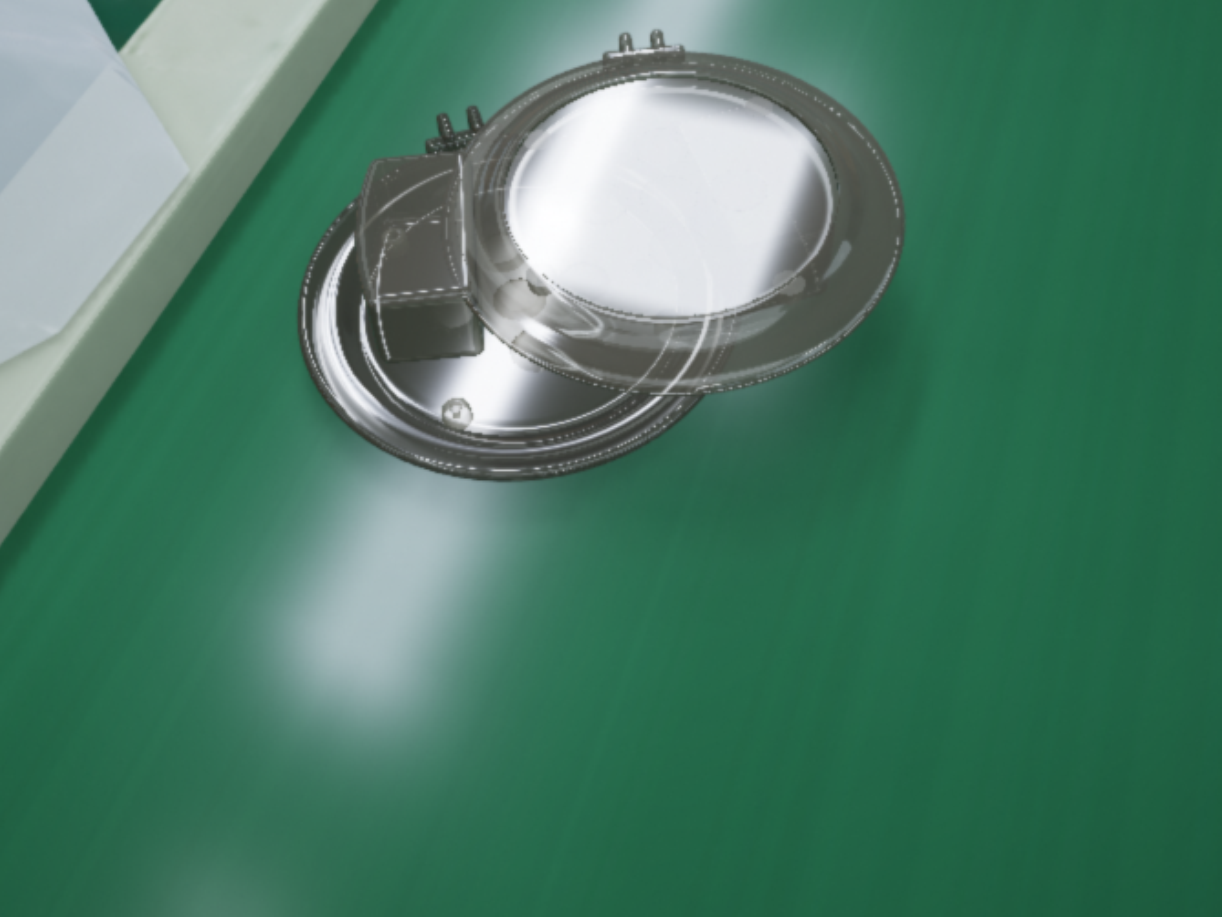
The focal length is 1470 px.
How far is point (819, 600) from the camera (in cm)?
26.0
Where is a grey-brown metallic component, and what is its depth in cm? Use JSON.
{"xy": [673, 225], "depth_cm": 28.3}
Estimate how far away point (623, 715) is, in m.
0.249
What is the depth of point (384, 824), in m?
0.240
